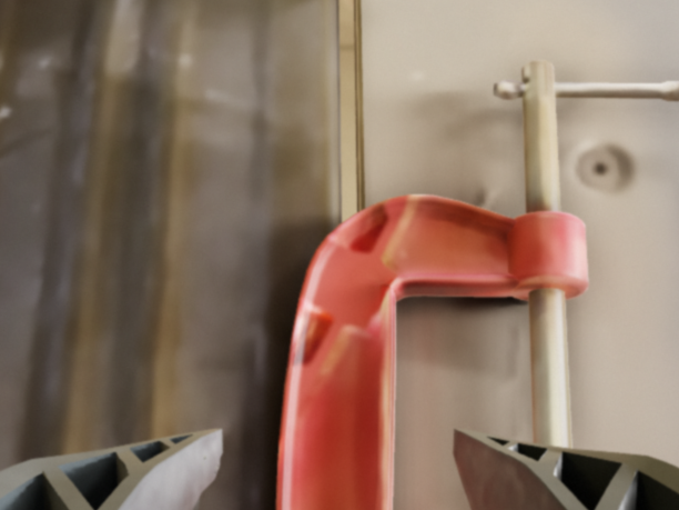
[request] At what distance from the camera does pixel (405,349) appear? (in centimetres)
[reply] In camera coordinates, pixel (405,349) has a depth of 18 cm.
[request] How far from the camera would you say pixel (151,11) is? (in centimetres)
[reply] Pixel (151,11) has a depth from the camera of 21 cm.
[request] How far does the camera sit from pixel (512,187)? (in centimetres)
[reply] Seen from the camera, pixel (512,187) lies at a depth of 19 cm.
